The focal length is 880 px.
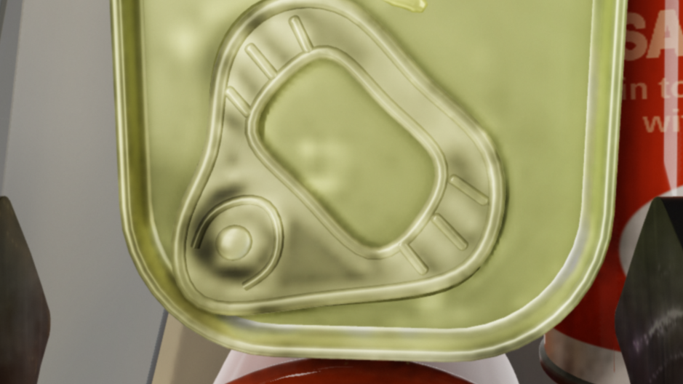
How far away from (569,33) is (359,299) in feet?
0.126

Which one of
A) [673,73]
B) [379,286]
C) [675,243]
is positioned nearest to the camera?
[675,243]

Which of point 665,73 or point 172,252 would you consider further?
point 665,73

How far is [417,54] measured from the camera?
9.9 centimetres

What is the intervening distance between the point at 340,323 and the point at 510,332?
0.066ft

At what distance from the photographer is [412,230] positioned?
3.99 inches

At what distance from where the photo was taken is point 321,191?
4.06 inches

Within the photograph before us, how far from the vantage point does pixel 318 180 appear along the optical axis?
103 millimetres

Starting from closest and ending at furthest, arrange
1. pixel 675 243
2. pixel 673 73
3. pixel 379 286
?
pixel 675 243 → pixel 379 286 → pixel 673 73

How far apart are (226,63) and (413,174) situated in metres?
0.025

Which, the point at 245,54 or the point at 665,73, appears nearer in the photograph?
the point at 245,54

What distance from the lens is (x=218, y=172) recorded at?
102mm

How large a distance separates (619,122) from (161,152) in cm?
5.2

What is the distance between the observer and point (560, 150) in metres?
0.100

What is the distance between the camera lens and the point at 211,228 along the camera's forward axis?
10.3cm

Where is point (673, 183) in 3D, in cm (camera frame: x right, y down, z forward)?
(5.0, -0.1, 13.2)

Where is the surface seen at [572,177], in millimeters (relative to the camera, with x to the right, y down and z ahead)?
(26, -2, 101)

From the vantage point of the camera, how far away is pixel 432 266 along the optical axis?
10.2cm

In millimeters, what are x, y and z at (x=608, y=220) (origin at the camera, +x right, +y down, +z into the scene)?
(30, 3, 98)

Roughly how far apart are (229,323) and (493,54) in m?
0.044

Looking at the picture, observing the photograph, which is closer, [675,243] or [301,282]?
[675,243]

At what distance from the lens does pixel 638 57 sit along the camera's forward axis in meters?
0.131
